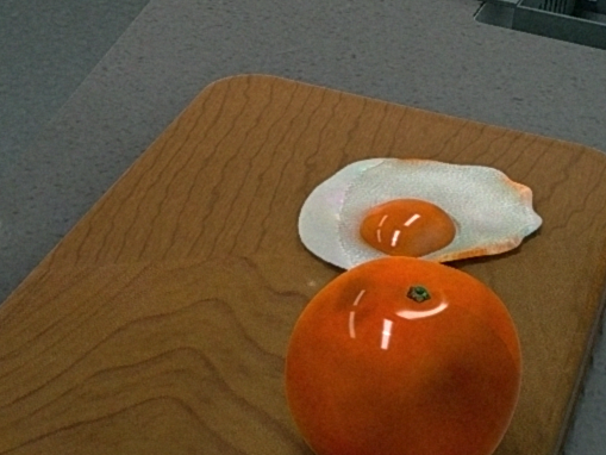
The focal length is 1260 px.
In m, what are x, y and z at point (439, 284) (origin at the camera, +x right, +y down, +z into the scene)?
(0.042, 0.018, 0.393)

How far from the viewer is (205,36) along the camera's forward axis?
2.327ft

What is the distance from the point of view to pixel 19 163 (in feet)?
1.951

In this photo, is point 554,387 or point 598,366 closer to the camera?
point 554,387

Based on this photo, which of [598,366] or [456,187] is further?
[456,187]

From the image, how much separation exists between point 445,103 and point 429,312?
295 millimetres

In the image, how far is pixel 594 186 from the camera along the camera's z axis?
570 millimetres

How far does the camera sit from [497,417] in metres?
0.385

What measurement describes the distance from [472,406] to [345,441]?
0.129 ft

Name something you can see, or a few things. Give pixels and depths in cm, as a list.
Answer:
- orange [445,343]: 37.5 cm
- fried egg [399,197]: 55.0 cm

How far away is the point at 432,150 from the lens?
1.931ft

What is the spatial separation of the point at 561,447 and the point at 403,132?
197mm

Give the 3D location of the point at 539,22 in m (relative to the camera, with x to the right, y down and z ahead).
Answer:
(0.140, -0.121, 0.753)

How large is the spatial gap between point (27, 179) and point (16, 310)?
11.9 cm

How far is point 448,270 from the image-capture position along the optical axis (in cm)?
40.2

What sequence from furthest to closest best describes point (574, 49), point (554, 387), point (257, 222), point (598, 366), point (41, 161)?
1. point (574, 49)
2. point (41, 161)
3. point (257, 222)
4. point (598, 366)
5. point (554, 387)

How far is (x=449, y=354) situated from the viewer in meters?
0.374

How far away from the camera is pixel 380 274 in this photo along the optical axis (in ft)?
1.297
